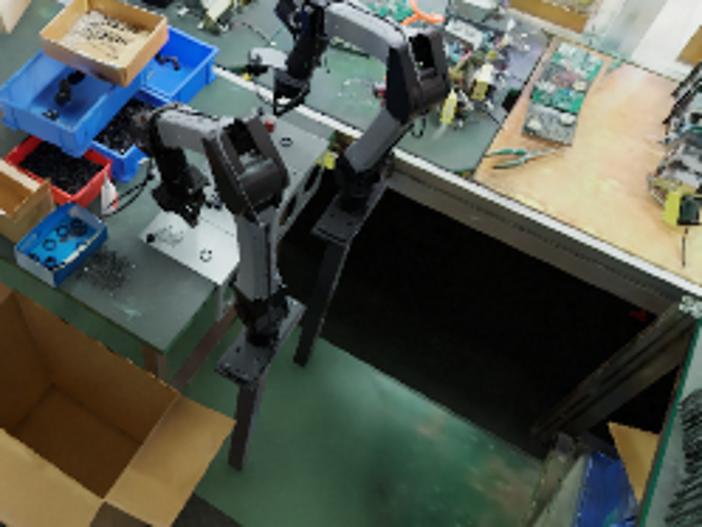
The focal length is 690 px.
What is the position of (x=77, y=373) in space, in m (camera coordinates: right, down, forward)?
(-0.719, 0.291, 1.702)

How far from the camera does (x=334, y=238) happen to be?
145.0 centimetres

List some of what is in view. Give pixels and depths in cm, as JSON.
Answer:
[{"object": "open cardboard box", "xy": [7, 415], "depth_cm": 173.1}]

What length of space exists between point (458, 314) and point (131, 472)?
48.35 inches

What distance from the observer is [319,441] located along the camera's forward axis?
2.002 meters

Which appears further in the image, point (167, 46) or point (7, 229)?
point (167, 46)

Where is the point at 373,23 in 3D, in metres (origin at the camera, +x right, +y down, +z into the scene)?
(0.030, -0.400, 1.185)

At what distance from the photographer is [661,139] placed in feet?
5.909

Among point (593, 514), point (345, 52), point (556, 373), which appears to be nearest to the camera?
point (345, 52)

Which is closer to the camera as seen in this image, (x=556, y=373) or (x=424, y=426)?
(x=424, y=426)

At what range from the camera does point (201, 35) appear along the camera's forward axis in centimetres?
173.6

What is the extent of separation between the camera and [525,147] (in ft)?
5.605

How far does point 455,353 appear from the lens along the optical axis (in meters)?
2.259

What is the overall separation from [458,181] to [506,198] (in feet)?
0.353

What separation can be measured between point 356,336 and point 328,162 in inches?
28.73

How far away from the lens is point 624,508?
1813mm

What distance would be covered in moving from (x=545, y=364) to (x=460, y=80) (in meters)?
0.961

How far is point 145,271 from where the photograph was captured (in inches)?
51.99
